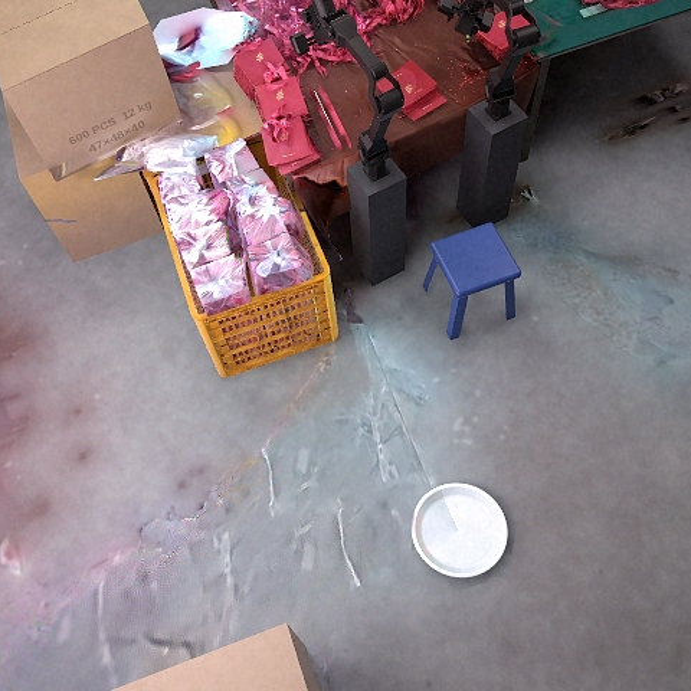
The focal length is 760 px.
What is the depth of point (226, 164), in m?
2.503
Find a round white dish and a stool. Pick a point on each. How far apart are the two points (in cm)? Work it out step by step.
Round white dish: at (442, 536), depth ≈ 235.3 cm
Stool: at (471, 259), depth ≈ 249.9 cm
Offset across the image ≈ 88.4 cm
Depth offset = 249.9 − 235.3 = 14.6 cm
Total distance = √(offset across the image² + depth offset²) = √(88.4² + 14.6²) = 89.6 cm
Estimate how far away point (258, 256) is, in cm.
230.1
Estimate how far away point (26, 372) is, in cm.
278.9
